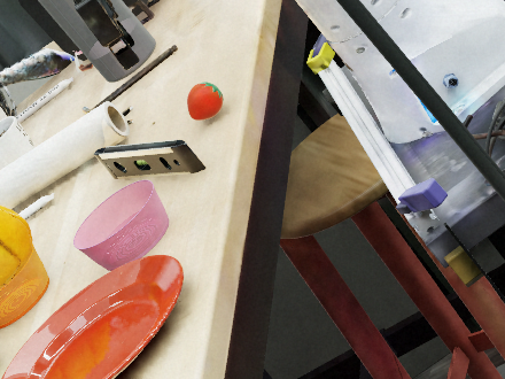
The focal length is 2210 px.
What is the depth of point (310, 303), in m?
4.01
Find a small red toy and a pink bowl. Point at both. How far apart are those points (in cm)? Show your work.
Small red toy: at (208, 99), depth ≈ 277.1 cm
Pink bowl: at (109, 230), depth ≈ 266.1 cm
Offset across the image ≈ 19.9 cm
Depth offset = 277.1 - 266.1 = 11.0 cm
Straight-line distance = sqrt(offset across the image^2 + depth offset^2) = sqrt(19.9^2 + 11.0^2) = 22.7 cm
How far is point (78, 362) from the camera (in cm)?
243.3
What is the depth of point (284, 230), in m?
3.21
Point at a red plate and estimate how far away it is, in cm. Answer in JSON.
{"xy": [110, 317], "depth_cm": 248.0}
